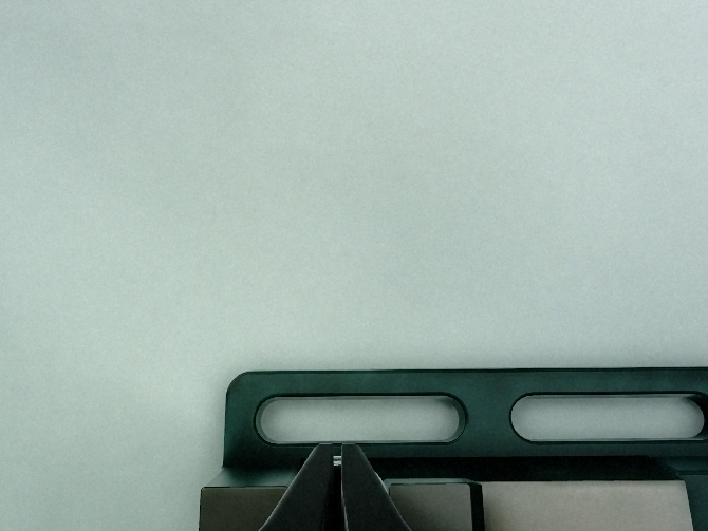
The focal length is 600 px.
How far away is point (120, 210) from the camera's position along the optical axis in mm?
193

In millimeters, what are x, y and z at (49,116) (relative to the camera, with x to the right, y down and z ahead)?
(-103, -50, 202)

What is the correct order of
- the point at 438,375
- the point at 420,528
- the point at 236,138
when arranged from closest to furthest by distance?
1. the point at 420,528
2. the point at 438,375
3. the point at 236,138

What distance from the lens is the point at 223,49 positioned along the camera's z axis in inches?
8.25

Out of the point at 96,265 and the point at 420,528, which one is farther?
the point at 96,265

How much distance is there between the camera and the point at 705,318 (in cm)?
18.6

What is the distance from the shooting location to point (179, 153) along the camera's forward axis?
0.20 meters

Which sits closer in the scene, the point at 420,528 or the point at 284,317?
the point at 420,528

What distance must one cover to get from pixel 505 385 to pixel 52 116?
171 mm

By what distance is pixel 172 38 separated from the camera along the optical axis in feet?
0.69

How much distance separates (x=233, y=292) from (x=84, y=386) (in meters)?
0.05

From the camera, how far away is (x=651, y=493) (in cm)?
14.7

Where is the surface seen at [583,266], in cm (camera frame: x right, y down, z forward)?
(7.2, 0.0, 19.0)

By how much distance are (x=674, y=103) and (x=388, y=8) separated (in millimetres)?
103

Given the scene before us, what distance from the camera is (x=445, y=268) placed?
18.9 centimetres

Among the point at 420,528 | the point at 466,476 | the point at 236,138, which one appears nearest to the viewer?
the point at 420,528

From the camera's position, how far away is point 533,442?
6.55 inches

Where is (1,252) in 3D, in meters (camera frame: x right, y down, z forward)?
(-0.112, -0.004, 0.188)

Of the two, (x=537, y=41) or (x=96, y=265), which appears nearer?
(x=96, y=265)

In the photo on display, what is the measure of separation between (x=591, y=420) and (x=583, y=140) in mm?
91

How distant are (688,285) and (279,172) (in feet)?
0.44

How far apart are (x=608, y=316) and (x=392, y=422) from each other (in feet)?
0.24

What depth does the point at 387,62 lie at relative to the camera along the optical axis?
0.685 feet
